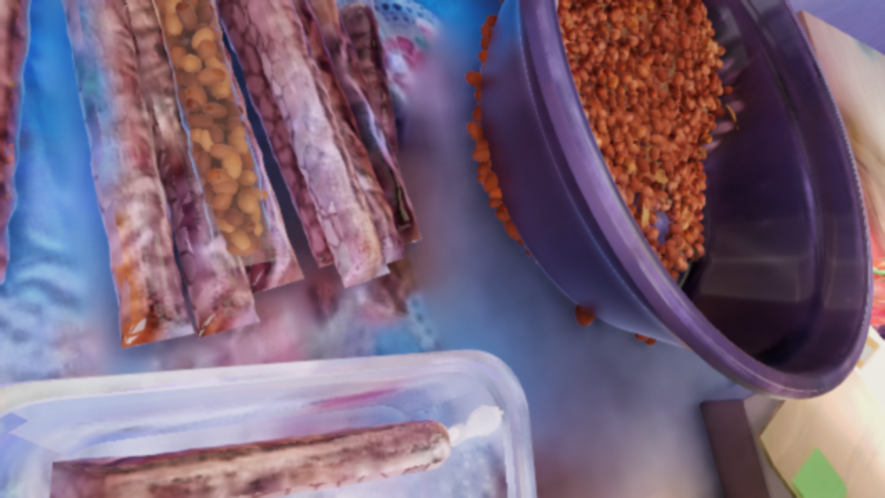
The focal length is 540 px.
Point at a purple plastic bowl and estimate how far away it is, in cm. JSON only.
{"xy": [799, 238], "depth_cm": 41.3}
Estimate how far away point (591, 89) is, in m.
0.391
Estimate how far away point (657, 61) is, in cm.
41.0
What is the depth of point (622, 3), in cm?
40.0
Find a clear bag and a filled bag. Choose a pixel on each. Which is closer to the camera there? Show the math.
Clear bag: pixel (217, 144), depth ≈ 19.4 cm
Filled bag: pixel (349, 209), depth ≈ 21.6 cm
Depths: 19.4 < 21.6
Closer to the camera: clear bag
